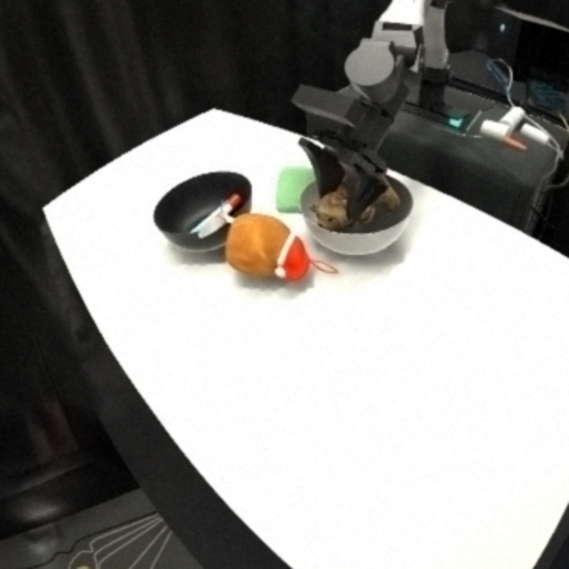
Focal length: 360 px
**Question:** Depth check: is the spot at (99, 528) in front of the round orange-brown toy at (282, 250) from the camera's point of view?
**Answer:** No

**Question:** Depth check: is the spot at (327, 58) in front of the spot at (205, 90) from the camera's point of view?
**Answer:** No

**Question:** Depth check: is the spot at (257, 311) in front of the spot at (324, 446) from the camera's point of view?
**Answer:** No

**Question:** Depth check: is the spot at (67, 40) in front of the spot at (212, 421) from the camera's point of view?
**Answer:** No

